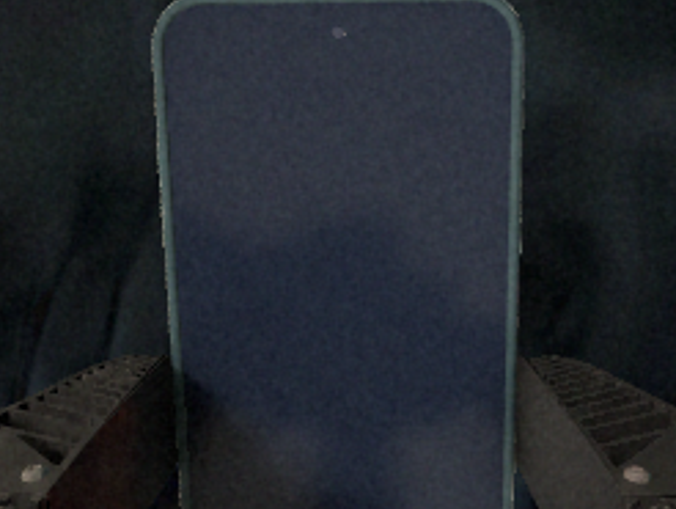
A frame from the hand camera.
> what is distance of pixel <512, 199> to the camera
144 mm
> what is distance of the smartphone at <289, 315> to the camera
150 mm
> what is distance of pixel <177, 414> to the camera
153 mm
> what is distance of pixel <31, 419> to the camera
125 mm
